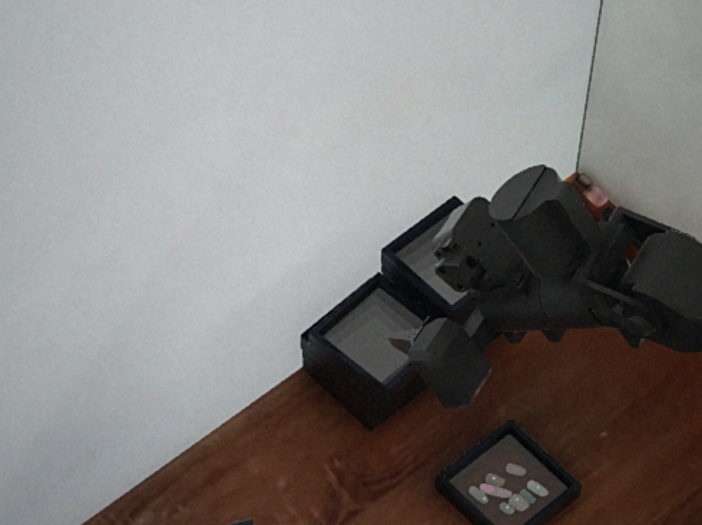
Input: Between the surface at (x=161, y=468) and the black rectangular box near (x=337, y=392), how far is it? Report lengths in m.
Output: About 0.17 m.
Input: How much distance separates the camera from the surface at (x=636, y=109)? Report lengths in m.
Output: About 2.48 m.
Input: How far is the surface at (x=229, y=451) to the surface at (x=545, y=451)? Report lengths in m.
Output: About 0.27 m.
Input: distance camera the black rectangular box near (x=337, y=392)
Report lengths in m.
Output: About 2.47 m.
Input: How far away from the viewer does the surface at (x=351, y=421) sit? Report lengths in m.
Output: About 2.47 m.
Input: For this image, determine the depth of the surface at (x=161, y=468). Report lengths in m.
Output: About 2.44 m.
